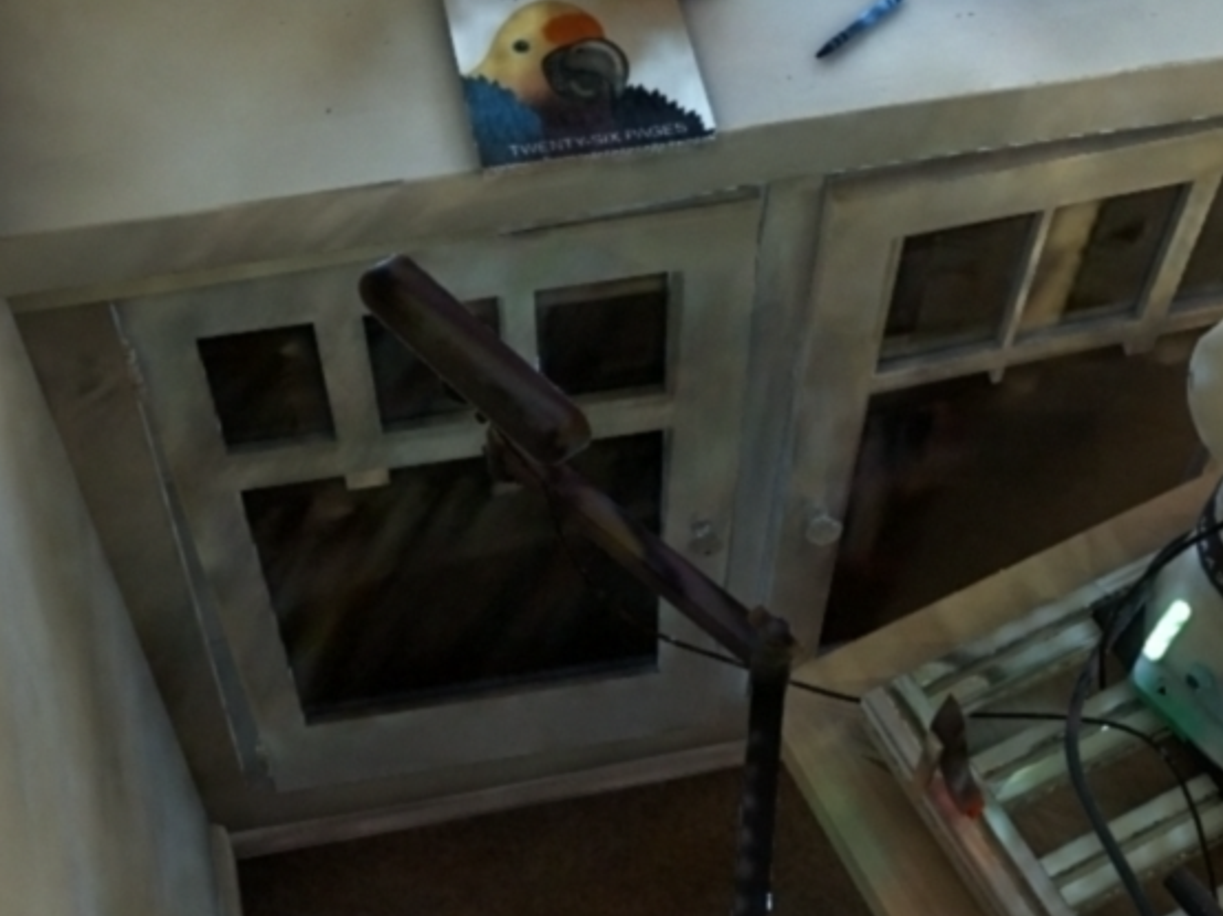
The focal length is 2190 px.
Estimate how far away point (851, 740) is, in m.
1.497
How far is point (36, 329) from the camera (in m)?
1.544
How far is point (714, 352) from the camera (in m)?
1.716
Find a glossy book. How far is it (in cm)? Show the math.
Location: (559, 62)
Edges: (459, 75), (688, 41)
Size in the image = sqrt((688 - 459)**2 + (75 - 41)**2) = 232 px
Real size ~ 15.9 cm
Depth = focal length * real size / size in the image = 2190 * 15.9 / 232 = 150.1 cm
